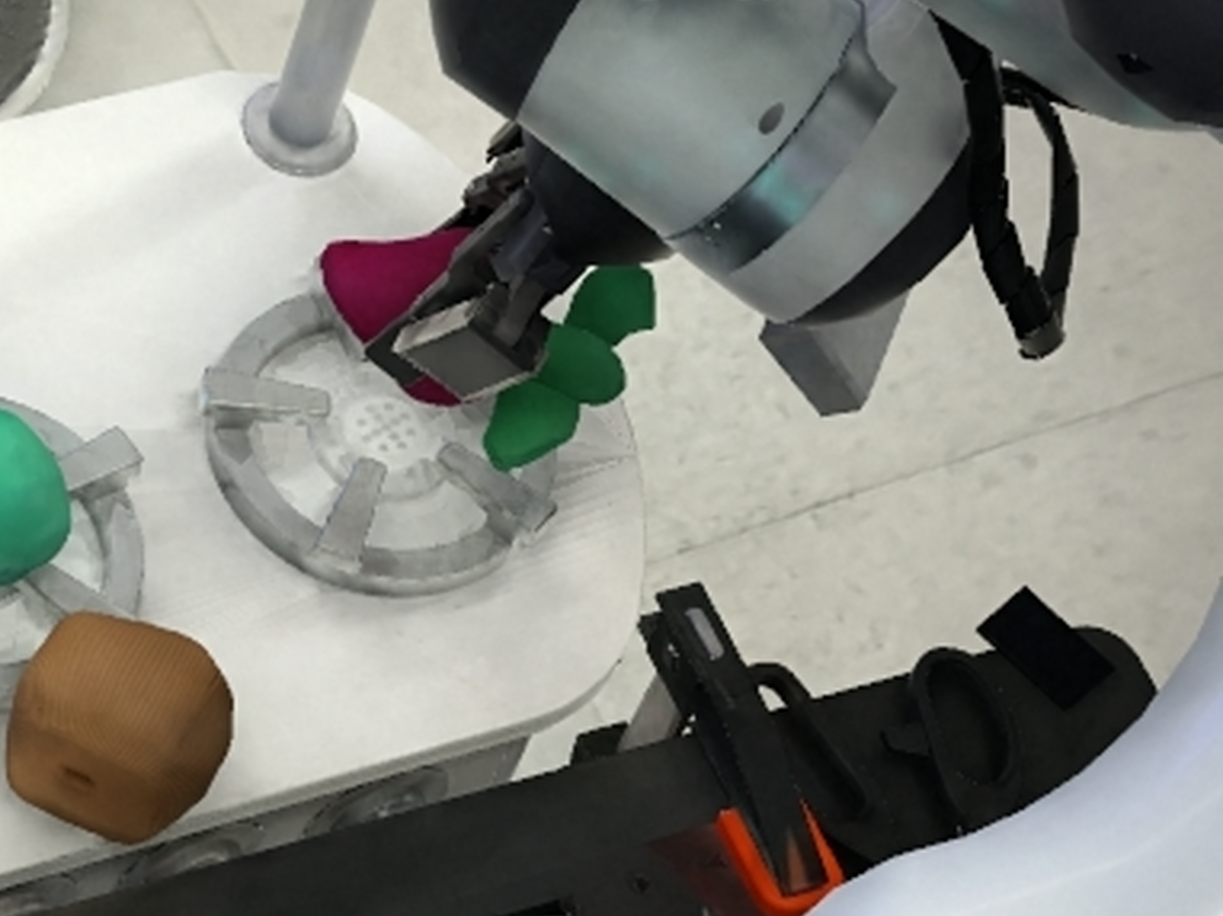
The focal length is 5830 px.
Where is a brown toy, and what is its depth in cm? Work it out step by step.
Position in the image: (126, 767)
Opposite edges: (19, 676), (217, 774)
Size in pixels = sqrt((217 - 19)^2 + (774 - 676)^2) = 221 px
Real size: about 7.9 cm
Distance from the camera = focal length * real size / size in pixels = 5830 * 7.9 / 221 = 208.4 cm
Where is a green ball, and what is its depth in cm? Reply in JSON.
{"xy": [17, 504], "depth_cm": 203.9}
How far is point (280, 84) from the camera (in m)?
2.214
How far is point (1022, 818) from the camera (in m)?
1.290
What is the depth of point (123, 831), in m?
2.031
